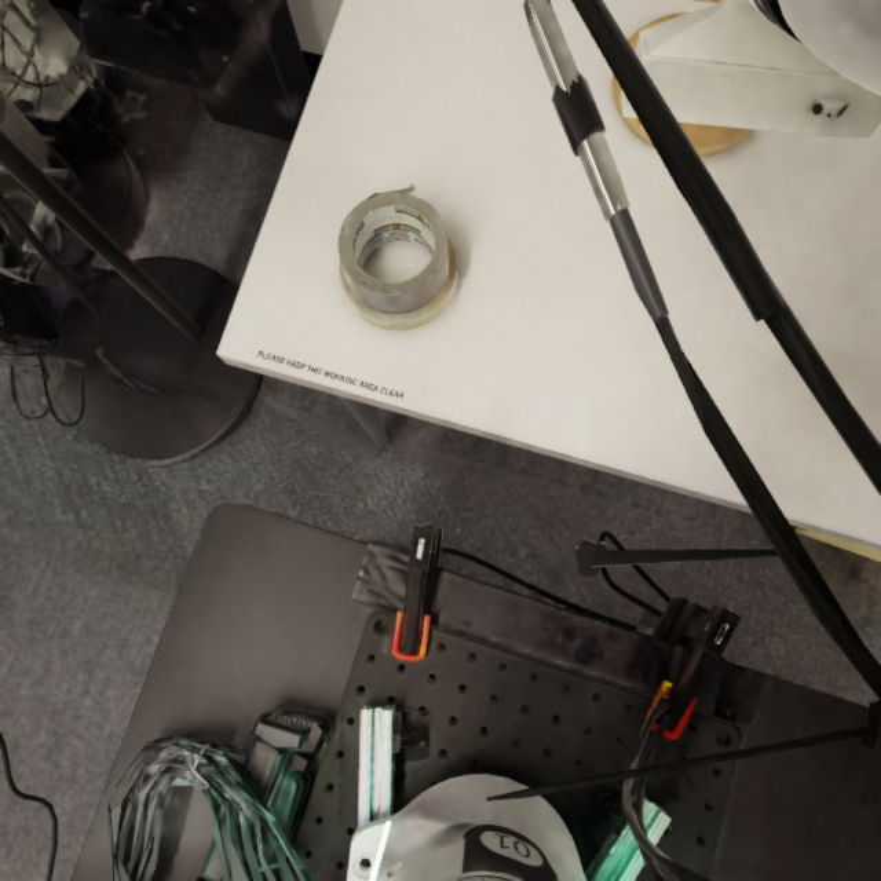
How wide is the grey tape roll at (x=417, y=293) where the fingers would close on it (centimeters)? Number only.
9.9
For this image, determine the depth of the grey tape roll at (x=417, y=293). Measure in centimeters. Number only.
68.4
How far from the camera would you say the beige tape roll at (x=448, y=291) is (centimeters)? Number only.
72.5
